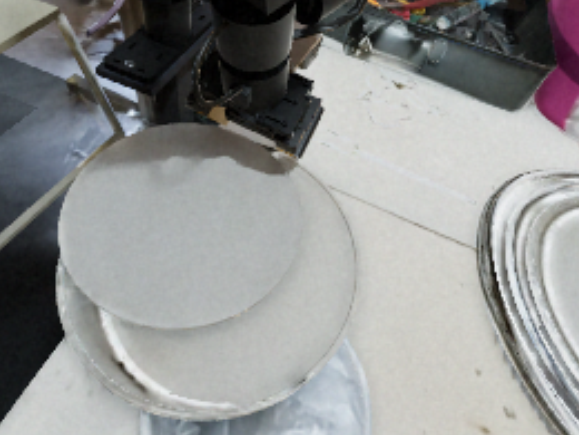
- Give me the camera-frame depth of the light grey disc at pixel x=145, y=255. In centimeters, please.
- about 31.9 centimeters
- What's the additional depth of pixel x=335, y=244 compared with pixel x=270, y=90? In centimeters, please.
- about 8.6 centimeters
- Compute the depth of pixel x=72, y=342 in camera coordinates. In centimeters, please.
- about 28.5 centimeters
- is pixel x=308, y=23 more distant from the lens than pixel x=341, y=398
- nope
